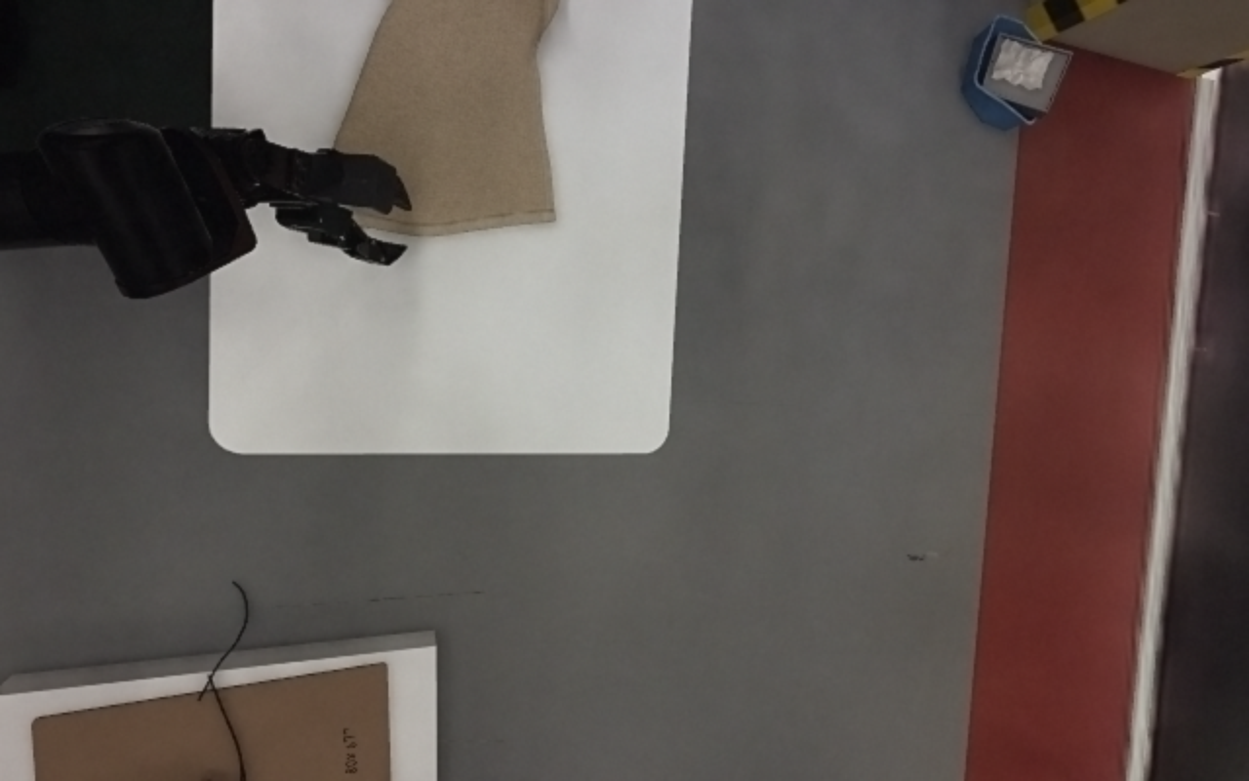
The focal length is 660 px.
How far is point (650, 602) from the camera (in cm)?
186.3
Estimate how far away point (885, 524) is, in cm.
210.6
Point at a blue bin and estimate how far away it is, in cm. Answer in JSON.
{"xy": [982, 100], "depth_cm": 205.2}
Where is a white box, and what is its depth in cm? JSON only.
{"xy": [406, 750], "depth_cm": 158.1}
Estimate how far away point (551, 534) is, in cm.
175.6
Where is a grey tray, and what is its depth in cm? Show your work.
Position in the image: (984, 82)
Opposite edges: (983, 62), (1059, 87)
Size in the image = √((1059 − 983)² + (87 − 62)²) = 80 px
Physical size ≈ 23.4 cm
Depth = focal length × physical size ÷ size in the image = 660 × 23.4 ÷ 80 = 193.0 cm
